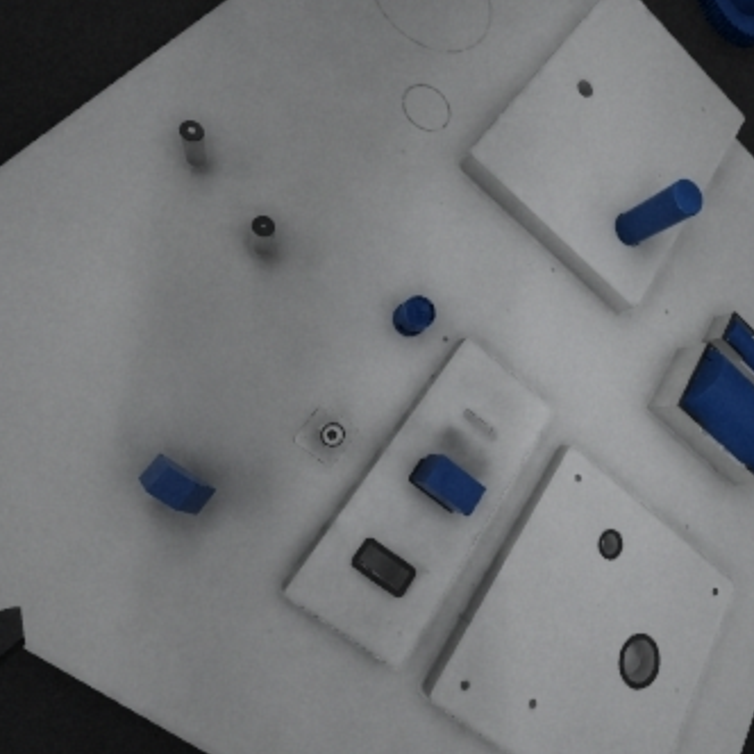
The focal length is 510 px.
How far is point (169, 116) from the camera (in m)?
0.191
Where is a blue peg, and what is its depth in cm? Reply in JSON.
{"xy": [634, 219], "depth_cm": 23.2}
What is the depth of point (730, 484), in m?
0.262
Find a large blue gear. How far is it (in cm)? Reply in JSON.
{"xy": [748, 21], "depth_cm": 32.5}
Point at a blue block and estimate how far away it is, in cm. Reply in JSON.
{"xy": [164, 478], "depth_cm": 14.9}
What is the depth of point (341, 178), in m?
0.212
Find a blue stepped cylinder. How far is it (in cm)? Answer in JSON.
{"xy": [414, 321], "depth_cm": 19.9}
